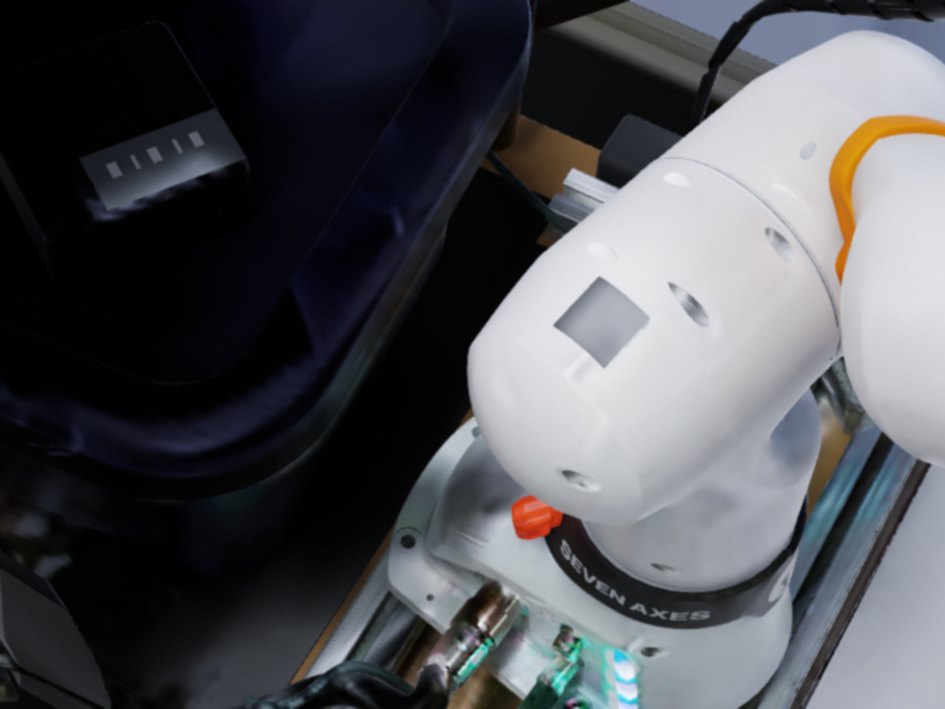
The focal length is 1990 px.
- Quick check: the small black box wider than 3 inches?
= Yes
- What distance is the small black box from the camera at, in inches?
= 40.3
